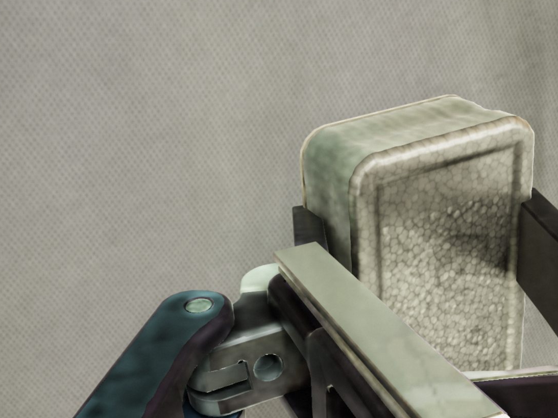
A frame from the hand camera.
From the lens, the surface at (548, 53) is about 25.3 cm away.
From the lens, the surface at (300, 162) is about 16.0 cm away.
From the lens, the surface at (394, 358) is about 8.7 cm away.
From the lens, the surface at (106, 370) is about 24.4 cm away.
